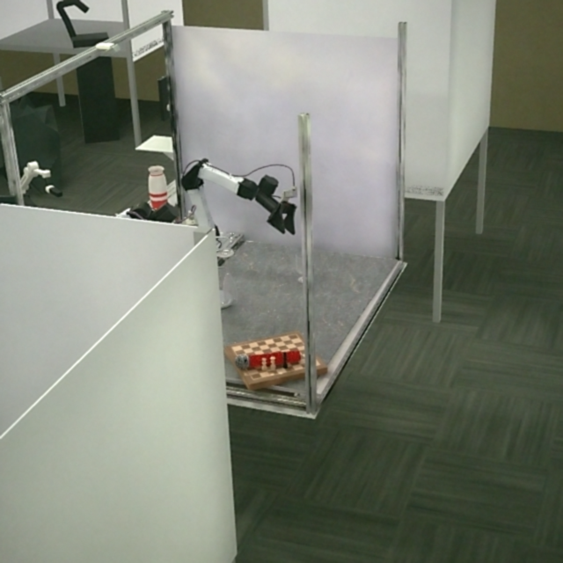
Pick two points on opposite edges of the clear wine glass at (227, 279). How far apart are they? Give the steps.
Actual span: about 22.0 cm
Opposite edges: (225, 249), (230, 305)
Span in the image = sqrt((230 - 225)^2 + (305 - 249)^2) = 56 px
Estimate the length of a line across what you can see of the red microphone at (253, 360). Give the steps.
Actual span: about 16.6 cm
Opposite edges: (234, 362), (282, 359)
Span in the image = sqrt((282 - 234)^2 + (362 - 359)^2) = 48 px
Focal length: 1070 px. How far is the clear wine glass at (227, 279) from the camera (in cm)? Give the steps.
Distance from the camera = focal length * actual span / span in the image = 1070 * 22.0 / 56 = 420.4 cm
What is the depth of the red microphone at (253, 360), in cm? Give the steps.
Distance from the camera = focal length * actual span / span in the image = 1070 * 16.6 / 48 = 370.0 cm
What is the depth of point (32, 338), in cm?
292.7
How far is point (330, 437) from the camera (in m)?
4.712
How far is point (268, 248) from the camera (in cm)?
470.2
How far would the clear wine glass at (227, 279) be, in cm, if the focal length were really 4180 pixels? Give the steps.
Distance from the camera = focal length * actual span / span in the image = 4180 * 22.0 / 56 = 1642.1 cm
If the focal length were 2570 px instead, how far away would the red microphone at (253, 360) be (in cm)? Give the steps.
Distance from the camera = focal length * actual span / span in the image = 2570 * 16.6 / 48 = 888.8 cm
